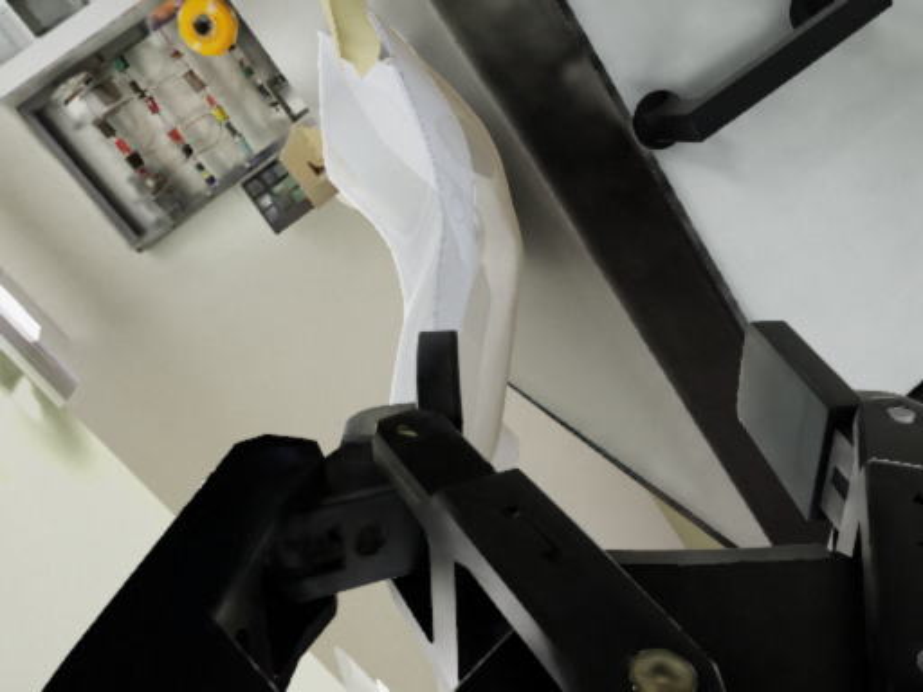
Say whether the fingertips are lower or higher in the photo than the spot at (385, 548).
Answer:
higher
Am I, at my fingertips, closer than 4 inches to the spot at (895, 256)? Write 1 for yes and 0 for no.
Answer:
0
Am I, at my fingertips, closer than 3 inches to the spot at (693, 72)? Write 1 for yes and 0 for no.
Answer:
0
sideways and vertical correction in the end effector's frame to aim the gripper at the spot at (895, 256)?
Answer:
6.2 inches right, 1.3 inches down
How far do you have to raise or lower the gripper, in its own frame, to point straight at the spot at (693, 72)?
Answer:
1.6 inches up
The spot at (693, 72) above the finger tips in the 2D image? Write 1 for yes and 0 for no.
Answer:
1
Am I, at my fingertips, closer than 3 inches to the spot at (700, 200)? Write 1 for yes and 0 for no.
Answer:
0
